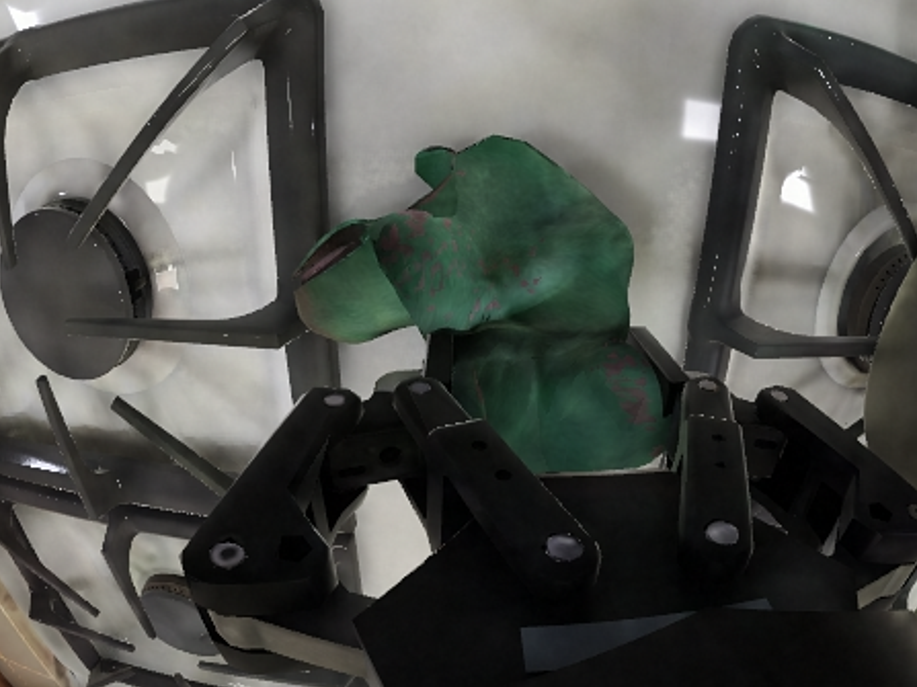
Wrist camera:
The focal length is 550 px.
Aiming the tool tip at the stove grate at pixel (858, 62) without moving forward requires 12.7 cm to the right and 10.5 cm up.
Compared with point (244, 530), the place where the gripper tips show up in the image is higher.
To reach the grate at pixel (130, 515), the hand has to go left.
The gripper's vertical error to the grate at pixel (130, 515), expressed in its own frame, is 11.3 cm down.
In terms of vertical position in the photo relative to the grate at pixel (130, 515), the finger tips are further up.
